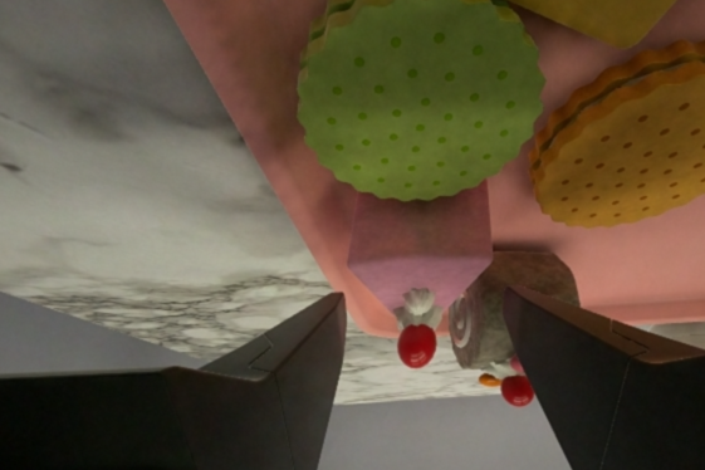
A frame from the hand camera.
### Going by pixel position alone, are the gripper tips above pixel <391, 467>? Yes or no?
yes

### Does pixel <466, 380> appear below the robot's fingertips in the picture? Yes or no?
yes

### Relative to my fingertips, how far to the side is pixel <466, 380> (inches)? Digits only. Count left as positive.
-3.0

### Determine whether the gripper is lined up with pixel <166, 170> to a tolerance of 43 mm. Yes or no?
no

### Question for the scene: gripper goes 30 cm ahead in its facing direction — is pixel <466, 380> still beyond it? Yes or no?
no

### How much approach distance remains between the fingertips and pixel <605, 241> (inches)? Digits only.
1.2

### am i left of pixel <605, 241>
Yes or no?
yes

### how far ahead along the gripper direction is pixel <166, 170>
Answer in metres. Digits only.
0.006

